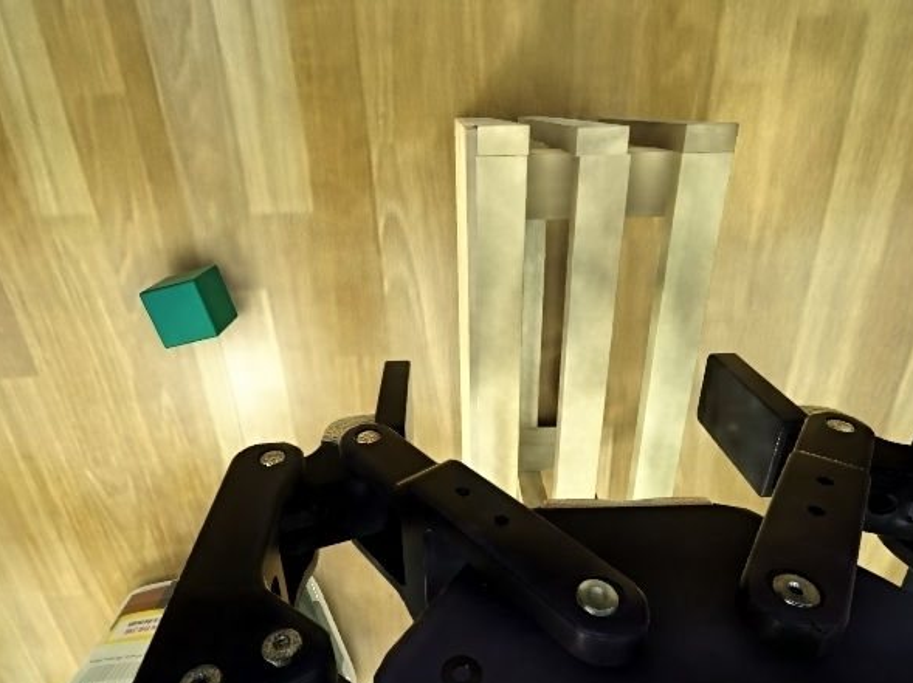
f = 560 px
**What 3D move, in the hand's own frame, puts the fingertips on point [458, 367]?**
Move the gripper 2.4 cm left, 4.3 cm down and 8.9 cm forward.

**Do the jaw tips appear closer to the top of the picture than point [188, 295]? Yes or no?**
No.

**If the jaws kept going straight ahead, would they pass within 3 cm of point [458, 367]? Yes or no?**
no

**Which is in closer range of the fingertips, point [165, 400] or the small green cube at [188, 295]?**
Looks like the small green cube at [188, 295].

